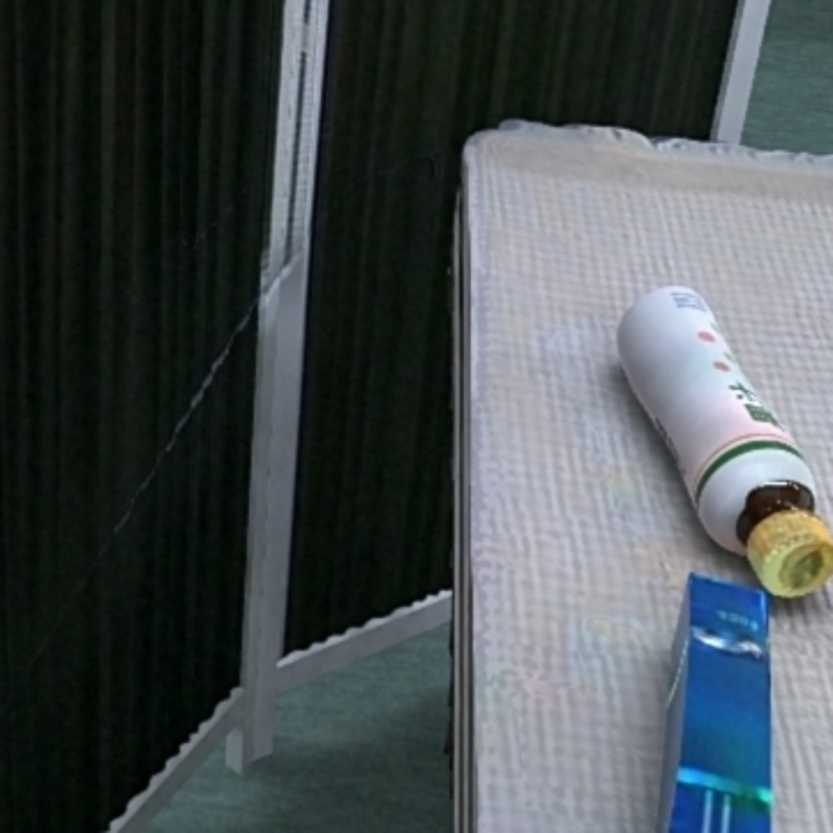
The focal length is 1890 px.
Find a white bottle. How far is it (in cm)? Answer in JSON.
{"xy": [767, 478], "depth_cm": 94.7}
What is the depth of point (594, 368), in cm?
110.7
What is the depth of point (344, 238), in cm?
148.6
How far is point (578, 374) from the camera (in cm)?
109.9
